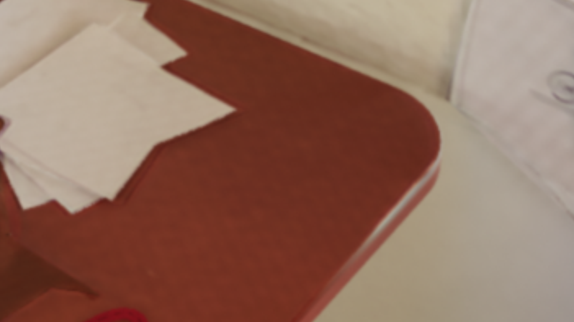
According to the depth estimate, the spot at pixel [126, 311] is 2.0 metres from the camera.
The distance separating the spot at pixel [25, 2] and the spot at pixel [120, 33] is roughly 0.1 metres.
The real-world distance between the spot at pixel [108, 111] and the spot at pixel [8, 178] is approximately 0.1 metres.
